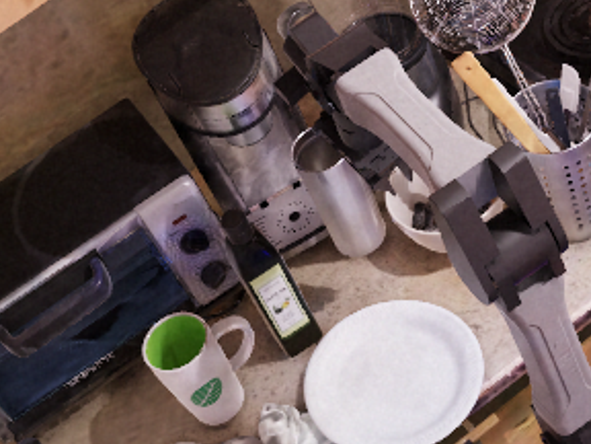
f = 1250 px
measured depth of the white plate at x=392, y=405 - 150 cm
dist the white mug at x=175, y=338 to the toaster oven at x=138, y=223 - 15 cm
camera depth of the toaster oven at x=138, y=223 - 155 cm
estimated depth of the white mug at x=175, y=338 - 154 cm
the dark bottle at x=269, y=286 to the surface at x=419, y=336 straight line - 21 cm
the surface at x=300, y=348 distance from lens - 159 cm
